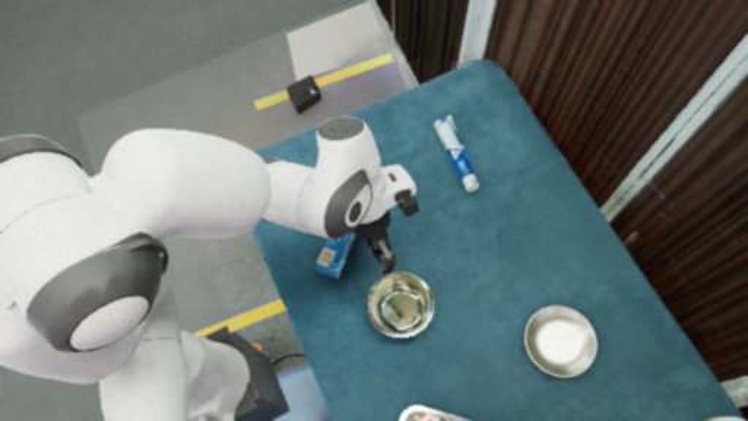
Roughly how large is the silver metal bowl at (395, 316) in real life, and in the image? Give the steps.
Actual span ≈ 12.6 cm
Endpoints: (400, 271), (400, 337)
Span in pixels = 337 − 271 = 66 px
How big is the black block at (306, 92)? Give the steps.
Actual span ≈ 11.6 cm
Endpoints: (290, 101), (318, 87)
Span in pixels = √((318 − 290)² + (101 − 87)²) = 31 px
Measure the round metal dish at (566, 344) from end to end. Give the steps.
Actual span ≈ 13.7 cm
Endpoints: (524, 341), (597, 341)
Span in pixels = 597 − 524 = 73 px
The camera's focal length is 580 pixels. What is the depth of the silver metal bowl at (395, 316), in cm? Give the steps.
Depth = focal length × actual span ÷ span in pixels = 580 × 12.6 ÷ 66 = 110.7 cm
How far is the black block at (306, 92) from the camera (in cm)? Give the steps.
Depth = focal length × actual span ÷ span in pixels = 580 × 11.6 ÷ 31 = 217.0 cm
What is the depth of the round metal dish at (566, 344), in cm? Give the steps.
Depth = focal length × actual span ÷ span in pixels = 580 × 13.7 ÷ 73 = 108.8 cm
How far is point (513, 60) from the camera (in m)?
1.318
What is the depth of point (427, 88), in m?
1.352
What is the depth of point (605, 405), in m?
1.062
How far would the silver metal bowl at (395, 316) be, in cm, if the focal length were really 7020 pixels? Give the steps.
Depth = focal length × actual span ÷ span in pixels = 7020 × 12.6 ÷ 66 = 1340.2 cm
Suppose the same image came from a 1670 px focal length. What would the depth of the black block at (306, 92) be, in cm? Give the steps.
Depth = focal length × actual span ÷ span in pixels = 1670 × 11.6 ÷ 31 = 624.9 cm
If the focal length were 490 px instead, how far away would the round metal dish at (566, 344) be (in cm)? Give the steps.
Depth = focal length × actual span ÷ span in pixels = 490 × 13.7 ÷ 73 = 92.0 cm
